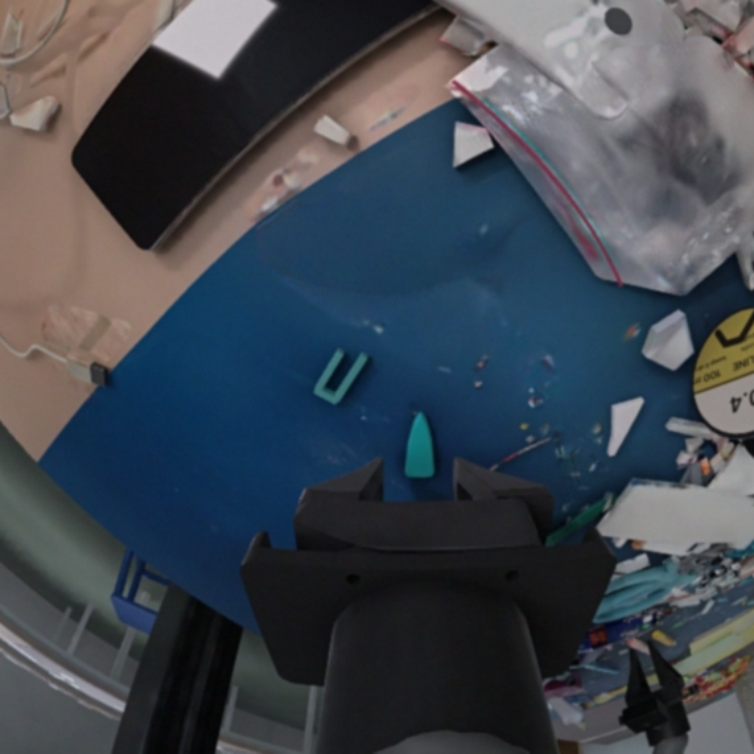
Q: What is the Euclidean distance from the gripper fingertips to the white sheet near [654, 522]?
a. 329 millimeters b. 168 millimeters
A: b.
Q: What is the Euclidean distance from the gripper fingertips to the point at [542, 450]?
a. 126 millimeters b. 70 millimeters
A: b.
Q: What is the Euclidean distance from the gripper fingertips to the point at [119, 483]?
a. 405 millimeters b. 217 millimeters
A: b.
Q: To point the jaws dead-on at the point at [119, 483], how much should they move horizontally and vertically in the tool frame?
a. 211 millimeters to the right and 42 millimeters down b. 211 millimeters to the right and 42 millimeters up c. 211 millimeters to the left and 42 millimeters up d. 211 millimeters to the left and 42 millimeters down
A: d.
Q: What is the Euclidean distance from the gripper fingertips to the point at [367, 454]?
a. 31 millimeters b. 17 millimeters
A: a.
